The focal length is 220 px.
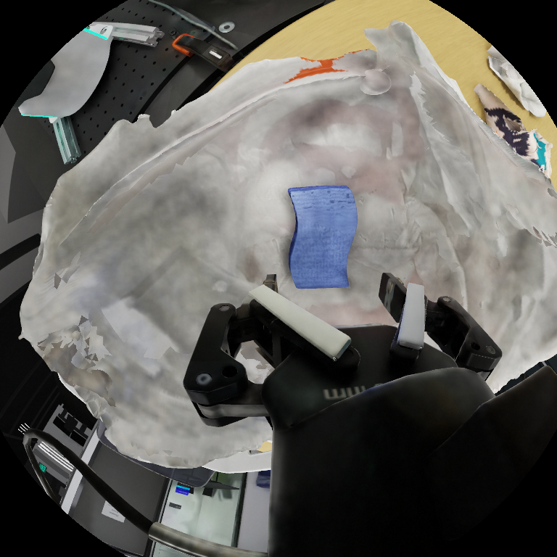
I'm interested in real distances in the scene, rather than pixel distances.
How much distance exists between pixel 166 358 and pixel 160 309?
0.038 m

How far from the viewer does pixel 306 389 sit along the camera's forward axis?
0.066 m

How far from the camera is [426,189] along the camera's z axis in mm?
191

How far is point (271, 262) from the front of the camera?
26.1 cm

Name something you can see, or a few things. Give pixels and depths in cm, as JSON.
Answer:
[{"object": "blue sponge", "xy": [316, 228], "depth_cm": 21.4}]

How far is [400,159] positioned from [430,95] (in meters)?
0.077

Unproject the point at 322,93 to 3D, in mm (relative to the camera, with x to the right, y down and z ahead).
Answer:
(33, -141, 121)

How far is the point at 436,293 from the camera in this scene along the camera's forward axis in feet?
0.728

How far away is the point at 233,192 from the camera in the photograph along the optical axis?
0.211 metres

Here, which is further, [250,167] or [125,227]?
[250,167]

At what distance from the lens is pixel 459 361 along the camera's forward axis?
0.236 feet

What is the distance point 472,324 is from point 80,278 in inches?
7.92

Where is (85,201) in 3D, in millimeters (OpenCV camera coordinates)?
(-92, -36, 70)

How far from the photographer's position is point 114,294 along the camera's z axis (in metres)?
0.102

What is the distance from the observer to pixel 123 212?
0.108 metres

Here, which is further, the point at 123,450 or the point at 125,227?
the point at 125,227

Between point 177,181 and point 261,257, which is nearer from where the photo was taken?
point 177,181

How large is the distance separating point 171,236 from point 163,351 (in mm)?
99
